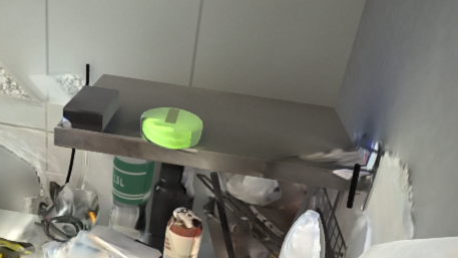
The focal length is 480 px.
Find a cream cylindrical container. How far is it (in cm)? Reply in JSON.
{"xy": [184, 240], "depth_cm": 93.6}
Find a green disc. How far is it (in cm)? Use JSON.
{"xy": [154, 127], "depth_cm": 68.6}
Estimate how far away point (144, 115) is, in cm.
71.4
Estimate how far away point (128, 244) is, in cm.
97.0
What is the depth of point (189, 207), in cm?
102.3
